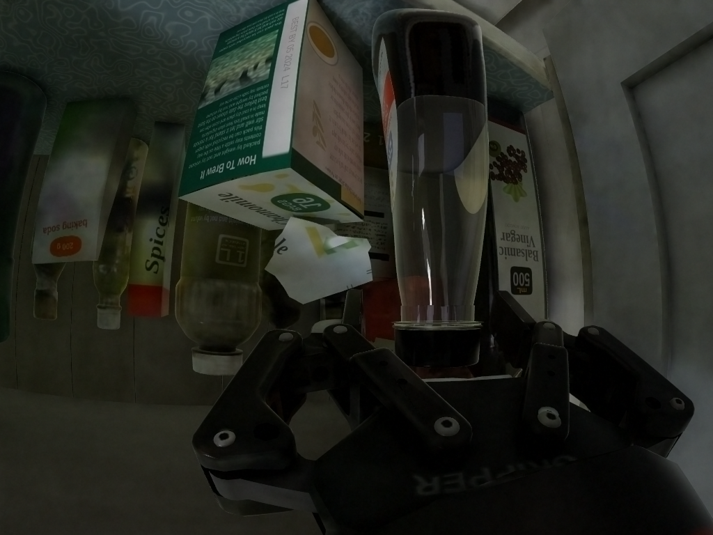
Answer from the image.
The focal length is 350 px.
The range from the camera to the clear bottle at (x=432, y=267) is 14.0 centimeters.
The camera sees point (x=222, y=437) at a depth of 6.7 centimeters.
Measured point to point, the clear bottle at (x=432, y=267) and point (x=606, y=108) are 12.9 centimeters apart.
The camera is separated from the small bottle at (x=49, y=304) by 22.5 centimeters.
Comparing how far point (x=331, y=58) and the plastic bottle at (x=205, y=306) are from the camera, the farther is the plastic bottle at (x=205, y=306).
Given point (x=286, y=421) and point (x=606, y=108), the farther one from the lens is point (x=606, y=108).
